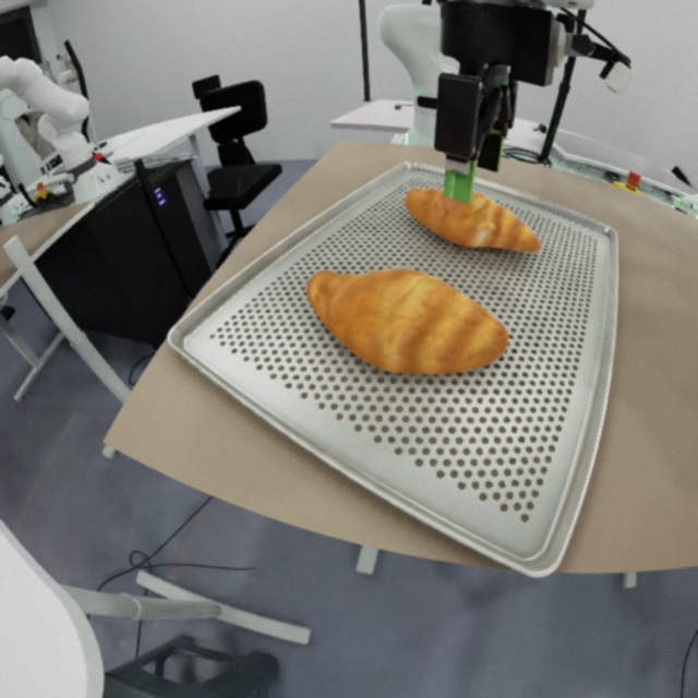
Which of the silver perforated metal tray at <440, 496> and the brown bread at <472, 231> is the camera farther from?
=> Probably the brown bread.
Where along the depth axis is the spot at pixel <369, 239>, counting from the camera?
=> I'd estimate 33.6 cm.
need distance the spot at pixel <251, 84> to the spot at pixel <676, 363>
=> My estimate is 210.2 cm.
